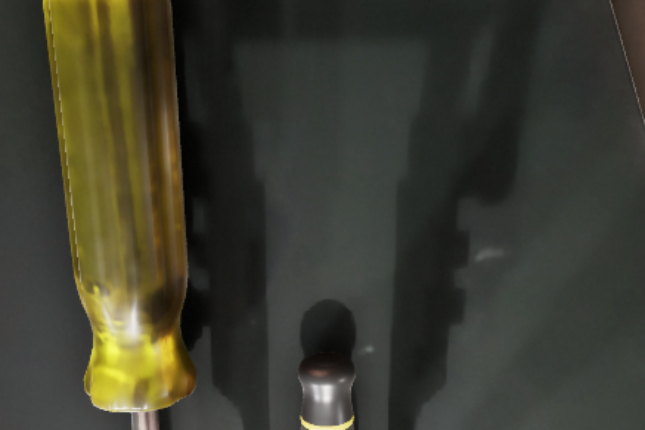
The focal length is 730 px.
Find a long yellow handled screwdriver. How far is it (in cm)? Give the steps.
Location: (139, 166)
Endpoints: (80, 298), (187, 286)
Size in the image = sqrt((187 - 80)^2 + (298 - 286)^2) = 108 px
Real size: about 2.1 cm
Distance from the camera = focal length * real size / size in the image = 730 * 2.1 / 108 = 14.2 cm
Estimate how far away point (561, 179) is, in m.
0.156
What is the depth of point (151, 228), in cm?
14.0
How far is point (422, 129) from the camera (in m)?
0.153
